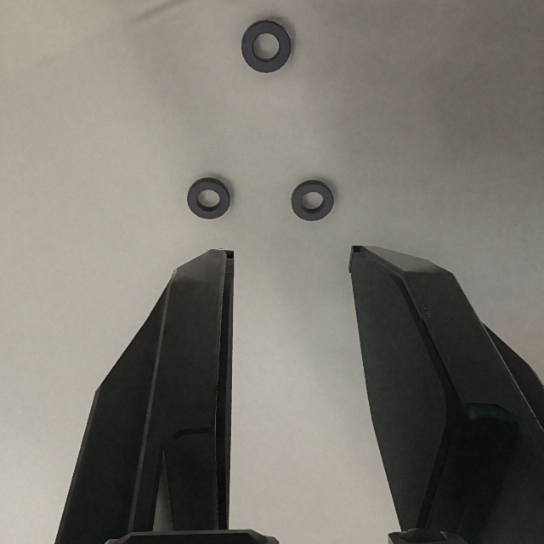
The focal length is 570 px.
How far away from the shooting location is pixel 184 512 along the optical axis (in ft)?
0.21

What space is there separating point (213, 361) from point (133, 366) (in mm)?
14

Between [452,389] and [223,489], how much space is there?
2.8 cm

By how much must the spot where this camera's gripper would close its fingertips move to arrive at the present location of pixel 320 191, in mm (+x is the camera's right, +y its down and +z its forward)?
(6, -15, 15)

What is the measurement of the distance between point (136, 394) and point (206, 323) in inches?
0.47

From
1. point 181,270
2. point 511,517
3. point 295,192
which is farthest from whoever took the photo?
point 295,192

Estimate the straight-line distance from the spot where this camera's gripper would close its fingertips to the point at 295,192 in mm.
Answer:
21

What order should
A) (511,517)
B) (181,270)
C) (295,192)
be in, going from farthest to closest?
(295,192) > (181,270) > (511,517)

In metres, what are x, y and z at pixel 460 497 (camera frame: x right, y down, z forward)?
(0.022, 0.026, 0.067)

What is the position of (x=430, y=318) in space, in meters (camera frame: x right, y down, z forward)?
(0.020, 0.006, 0.070)

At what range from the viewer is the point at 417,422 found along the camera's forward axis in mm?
70

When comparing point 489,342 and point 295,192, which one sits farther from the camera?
point 295,192

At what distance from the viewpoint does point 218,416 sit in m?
0.06

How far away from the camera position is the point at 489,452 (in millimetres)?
62

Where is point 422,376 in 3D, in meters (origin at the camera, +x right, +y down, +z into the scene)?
(0.018, 0.013, 0.068)

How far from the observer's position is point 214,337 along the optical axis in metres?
0.07

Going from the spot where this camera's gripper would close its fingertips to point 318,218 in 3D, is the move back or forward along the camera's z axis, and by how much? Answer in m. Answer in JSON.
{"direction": "forward", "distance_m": 0.019}

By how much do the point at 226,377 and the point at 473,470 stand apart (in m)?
0.03

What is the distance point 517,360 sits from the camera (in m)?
0.07

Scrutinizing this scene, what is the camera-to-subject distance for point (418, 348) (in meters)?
0.07

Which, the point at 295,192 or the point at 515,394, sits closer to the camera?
the point at 515,394

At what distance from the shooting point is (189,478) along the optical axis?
61 mm

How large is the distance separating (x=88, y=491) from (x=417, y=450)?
39 millimetres

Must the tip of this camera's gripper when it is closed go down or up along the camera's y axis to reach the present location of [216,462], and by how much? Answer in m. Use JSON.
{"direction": "down", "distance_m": 0.023}

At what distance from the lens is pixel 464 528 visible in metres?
0.07
